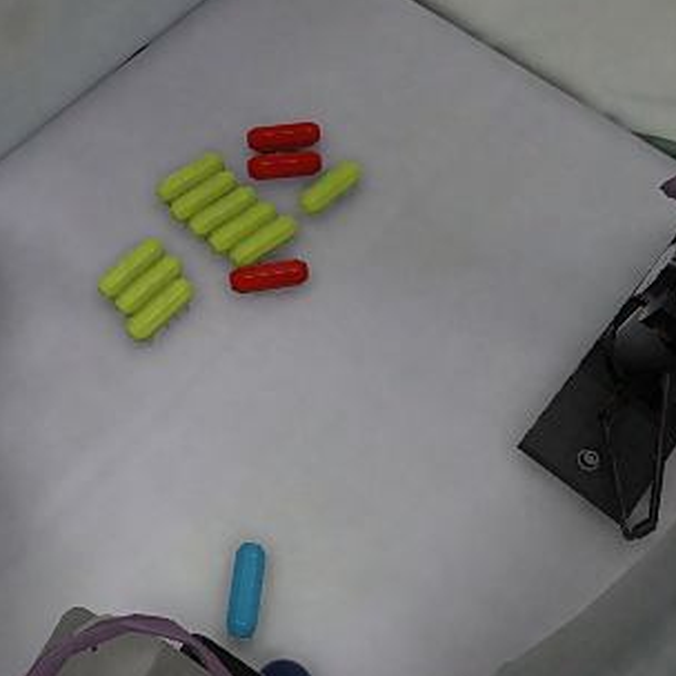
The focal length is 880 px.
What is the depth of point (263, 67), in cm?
66.9
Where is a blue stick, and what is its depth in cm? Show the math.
Position in the image: (239, 612)
Opposite edges: (239, 637), (252, 542)
Size in the image = √((252 - 239)² + (637 - 542)²) = 96 px
Physical size ≈ 5.2 cm
Distance from the camera = focal length · physical size / size in the image = 880 · 5.2 / 96 = 47.7 cm
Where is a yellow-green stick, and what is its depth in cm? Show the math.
Position in the image: (125, 270)
Opposite edges: (100, 295), (159, 241)
Size in the image = √((159 - 100)² + (295 - 241)²) = 80 px
Physical size ≈ 5.3 cm
Distance from the camera = focal length · physical size / size in the image = 880 · 5.3 / 80 = 58.3 cm
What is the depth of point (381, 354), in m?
0.573
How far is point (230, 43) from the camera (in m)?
0.678
